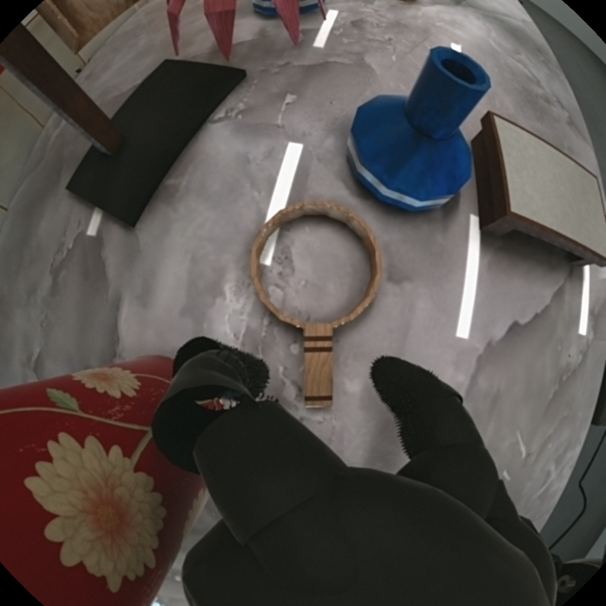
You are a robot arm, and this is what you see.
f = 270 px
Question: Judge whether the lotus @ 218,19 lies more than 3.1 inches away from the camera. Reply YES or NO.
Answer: YES

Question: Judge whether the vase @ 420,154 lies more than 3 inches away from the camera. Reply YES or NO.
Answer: YES

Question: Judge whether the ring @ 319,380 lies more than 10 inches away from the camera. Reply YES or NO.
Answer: NO

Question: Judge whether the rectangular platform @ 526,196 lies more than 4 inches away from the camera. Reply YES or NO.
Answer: YES

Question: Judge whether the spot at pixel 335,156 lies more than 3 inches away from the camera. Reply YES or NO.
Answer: YES

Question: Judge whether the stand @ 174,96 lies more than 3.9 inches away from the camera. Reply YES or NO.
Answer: YES

